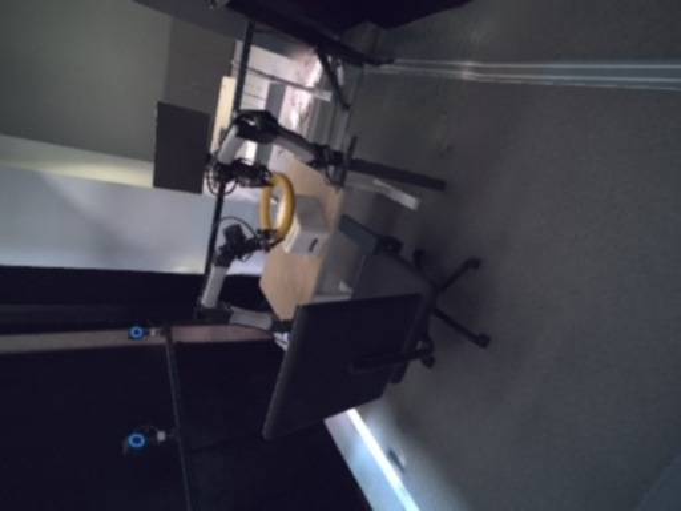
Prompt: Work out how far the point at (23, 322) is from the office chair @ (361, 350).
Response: 2.22 meters.

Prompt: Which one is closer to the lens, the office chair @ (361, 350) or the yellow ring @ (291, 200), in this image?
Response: The office chair.

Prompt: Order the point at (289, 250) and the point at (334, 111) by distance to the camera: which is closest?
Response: The point at (289, 250).

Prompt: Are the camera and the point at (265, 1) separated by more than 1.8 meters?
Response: Yes.

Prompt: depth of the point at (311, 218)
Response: 1.49 meters.

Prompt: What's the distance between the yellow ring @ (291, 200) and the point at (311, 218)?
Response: 0.14 meters.

